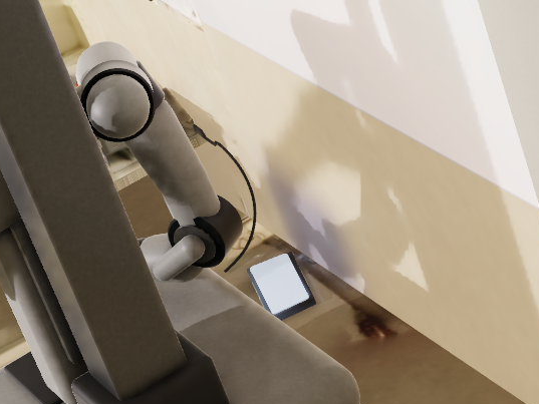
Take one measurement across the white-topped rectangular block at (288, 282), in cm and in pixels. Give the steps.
Real span: about 7.7 cm
Opposite edges: (259, 297), (304, 275)
Apparent span = sqrt((304 - 259)^2 + (297 - 275)^2) = 50 px
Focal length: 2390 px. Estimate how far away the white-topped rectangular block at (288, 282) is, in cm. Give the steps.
Distance = focal length * real span / apparent span = 2390 * 7.7 / 50 = 368.1 cm
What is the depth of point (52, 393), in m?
3.249
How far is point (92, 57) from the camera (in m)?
3.127
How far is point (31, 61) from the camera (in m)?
2.803
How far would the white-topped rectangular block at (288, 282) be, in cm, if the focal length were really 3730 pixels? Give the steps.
Distance = focal length * real span / apparent span = 3730 * 7.7 / 50 = 574.4 cm
